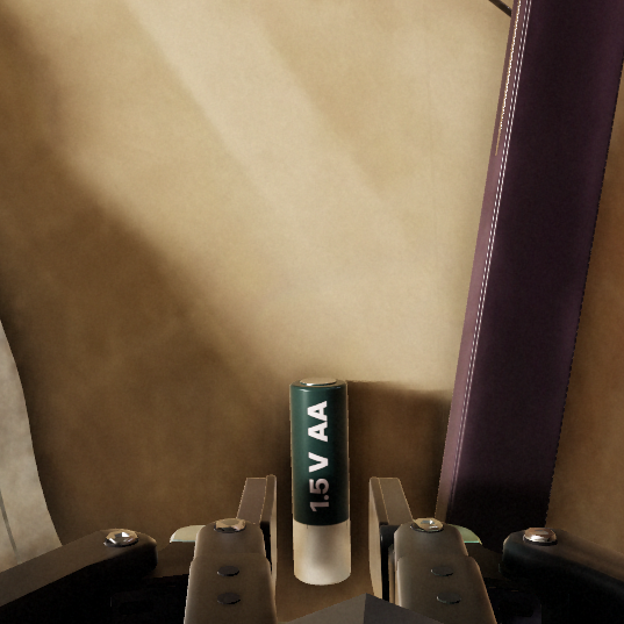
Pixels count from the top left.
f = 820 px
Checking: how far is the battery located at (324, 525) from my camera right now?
approx. 19.8 cm

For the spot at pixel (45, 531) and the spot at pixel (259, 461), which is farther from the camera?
the spot at pixel (259, 461)

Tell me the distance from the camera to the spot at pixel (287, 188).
approx. 20.4 cm

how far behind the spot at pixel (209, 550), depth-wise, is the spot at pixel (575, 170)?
approx. 6.2 cm

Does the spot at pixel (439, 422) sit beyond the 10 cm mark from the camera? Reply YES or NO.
YES

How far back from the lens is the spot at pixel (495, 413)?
approx. 20.3 cm

